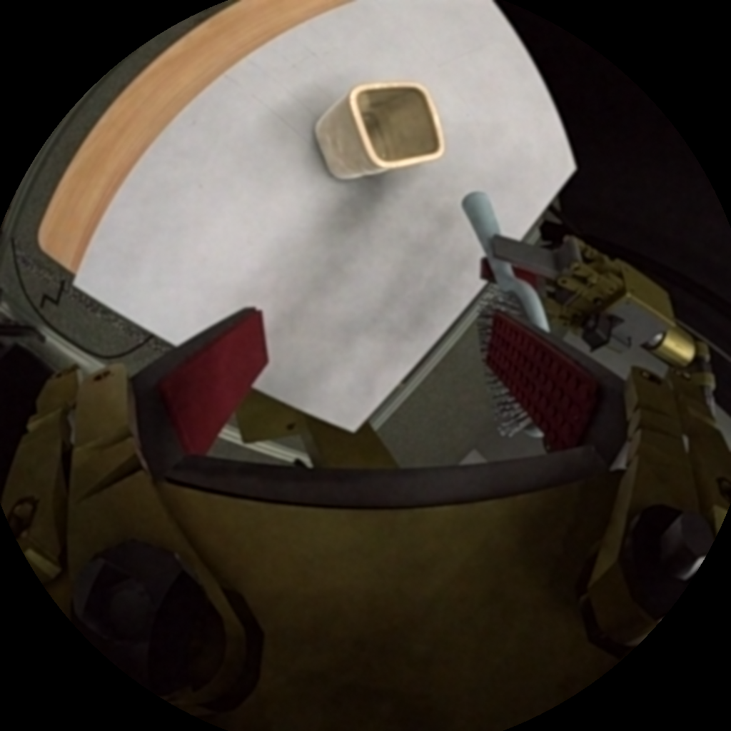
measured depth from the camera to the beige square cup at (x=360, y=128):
15 centimetres
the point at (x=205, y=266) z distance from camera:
24 centimetres
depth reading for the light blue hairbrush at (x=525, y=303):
15 centimetres
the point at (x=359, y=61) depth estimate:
17 centimetres
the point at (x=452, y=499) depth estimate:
2 centimetres
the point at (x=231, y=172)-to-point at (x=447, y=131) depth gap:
6 centimetres
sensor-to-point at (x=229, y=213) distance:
22 centimetres
